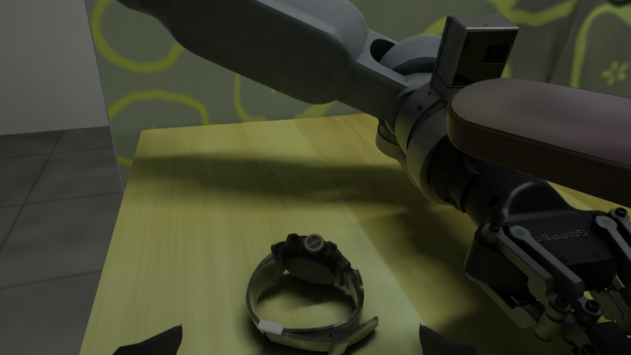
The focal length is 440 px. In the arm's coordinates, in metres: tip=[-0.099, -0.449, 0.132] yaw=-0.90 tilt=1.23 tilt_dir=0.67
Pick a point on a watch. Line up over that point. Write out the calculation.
Watch: pixel (294, 256)
Going straight down, the gripper lands: below the picture
Gap right in the picture ≈ -0.006 m
Gap up in the picture ≈ 0.074 m
Picture right, in the arm's axes = (cos(yaw), sin(yaw)) = (cos(-0.90), sin(-0.90)) = (0.622, -0.783)
Picture up, in the arm's axes = (-sin(yaw), cos(yaw)) = (0.783, 0.622)
Move = gap right × picture right + gap up × picture up = -0.006 × (0.622, -0.783) + 0.074 × (0.783, 0.622) = (0.054, 0.051) m
Goal = tip + move = (-0.099, -0.449) + (0.054, 0.051) = (-0.045, -0.398) m
Length of the move = √(0.054² + 0.051²) = 0.074 m
Lined up before moving (within 0.02 m)? 0.074 ≥ 0.02, so no
